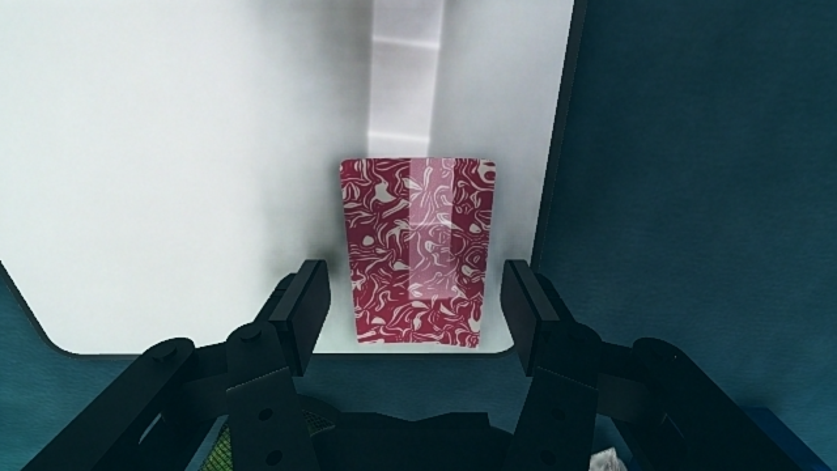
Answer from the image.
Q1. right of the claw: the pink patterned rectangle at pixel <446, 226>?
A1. Yep

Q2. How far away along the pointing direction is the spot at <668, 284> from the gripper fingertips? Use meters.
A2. 0.018m

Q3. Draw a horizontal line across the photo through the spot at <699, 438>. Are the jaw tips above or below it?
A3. Above

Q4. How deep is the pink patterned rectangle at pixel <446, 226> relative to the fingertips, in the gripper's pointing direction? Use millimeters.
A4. 10mm

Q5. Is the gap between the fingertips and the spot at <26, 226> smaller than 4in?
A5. Nope

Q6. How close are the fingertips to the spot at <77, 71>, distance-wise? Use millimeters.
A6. 133mm

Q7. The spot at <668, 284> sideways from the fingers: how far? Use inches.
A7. Right 4.6in

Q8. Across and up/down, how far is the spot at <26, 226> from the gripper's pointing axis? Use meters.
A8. Left 0.156m, up 0.018m

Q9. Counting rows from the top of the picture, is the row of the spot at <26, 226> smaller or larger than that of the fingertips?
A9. Smaller

